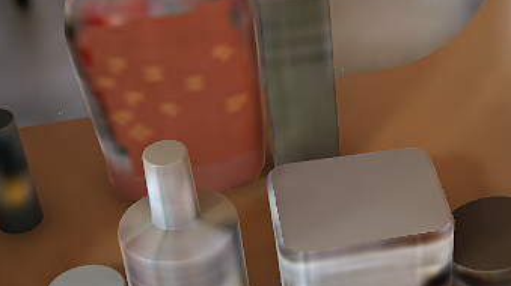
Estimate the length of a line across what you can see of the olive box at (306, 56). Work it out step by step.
Physical size ≈ 4.1 cm
Edges: (260, 62), (333, 54)
Size in the image = sqrt((333 - 260)^2 + (62 - 54)^2) = 73 px
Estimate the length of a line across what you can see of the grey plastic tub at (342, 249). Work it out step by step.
Physical size ≈ 9.2 cm
Edges: (275, 245), (453, 218)
Size in the image = sqrt((453 - 275)^2 + (245 - 218)^2) = 180 px
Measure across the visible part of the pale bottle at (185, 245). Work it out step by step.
Physical size ≈ 5.8 cm
Edges: (123, 258), (240, 235)
Size in the image = sqrt((240 - 123)^2 + (258 - 235)^2) = 119 px
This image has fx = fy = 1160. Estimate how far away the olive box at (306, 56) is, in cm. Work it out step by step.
Distance from the camera = focal length * physical size / size in the image = 1160 * 4.1 / 73 = 65.2 cm
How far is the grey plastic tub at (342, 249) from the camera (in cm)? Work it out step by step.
Distance from the camera = focal length * physical size / size in the image = 1160 * 9.2 / 180 = 59.3 cm
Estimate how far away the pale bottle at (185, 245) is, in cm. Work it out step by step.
Distance from the camera = focal length * physical size / size in the image = 1160 * 5.8 / 119 = 56.5 cm
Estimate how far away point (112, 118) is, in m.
0.656
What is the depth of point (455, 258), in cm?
61.5
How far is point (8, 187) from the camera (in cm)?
65.7
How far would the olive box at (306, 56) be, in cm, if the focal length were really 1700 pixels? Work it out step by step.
Distance from the camera = focal length * physical size / size in the image = 1700 * 4.1 / 73 = 95.5 cm
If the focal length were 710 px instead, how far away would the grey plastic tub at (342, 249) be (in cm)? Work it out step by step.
Distance from the camera = focal length * physical size / size in the image = 710 * 9.2 / 180 = 36.3 cm
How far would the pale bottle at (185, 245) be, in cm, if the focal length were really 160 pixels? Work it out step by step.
Distance from the camera = focal length * physical size / size in the image = 160 * 5.8 / 119 = 7.8 cm
